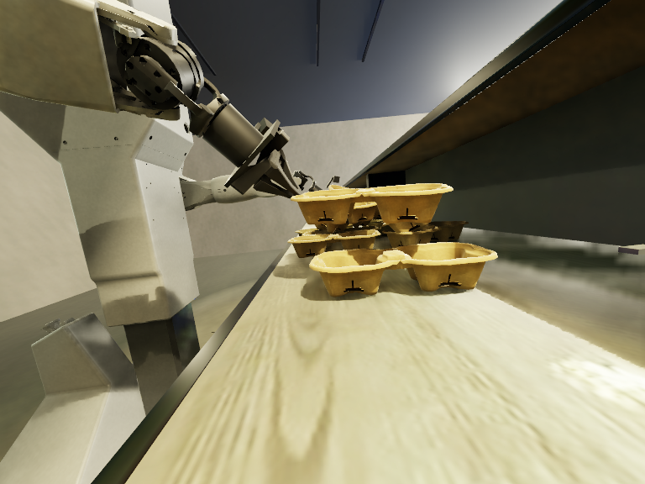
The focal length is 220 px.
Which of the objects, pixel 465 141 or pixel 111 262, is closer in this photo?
pixel 111 262

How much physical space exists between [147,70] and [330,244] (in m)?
0.484

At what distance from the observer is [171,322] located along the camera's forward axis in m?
0.592

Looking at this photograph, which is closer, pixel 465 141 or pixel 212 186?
pixel 465 141

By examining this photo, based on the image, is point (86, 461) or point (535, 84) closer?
point (535, 84)

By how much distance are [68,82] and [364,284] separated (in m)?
0.356

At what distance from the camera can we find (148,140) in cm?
50.6

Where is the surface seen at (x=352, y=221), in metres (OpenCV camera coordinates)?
(0.069, -0.048, 0.518)

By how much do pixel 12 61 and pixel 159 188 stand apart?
1.372 ft

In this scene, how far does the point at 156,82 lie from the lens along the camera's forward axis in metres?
0.229

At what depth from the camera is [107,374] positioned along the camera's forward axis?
61.9cm

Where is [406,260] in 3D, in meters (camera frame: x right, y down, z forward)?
(0.095, 0.022, 0.254)

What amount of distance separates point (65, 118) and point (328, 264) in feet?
2.117

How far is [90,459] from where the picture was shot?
508mm

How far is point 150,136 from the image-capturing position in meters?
0.509

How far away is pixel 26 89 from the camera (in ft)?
0.658

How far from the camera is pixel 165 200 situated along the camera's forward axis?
0.596 m

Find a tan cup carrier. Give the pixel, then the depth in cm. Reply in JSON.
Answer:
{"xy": [312, 206], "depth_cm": 31.9}
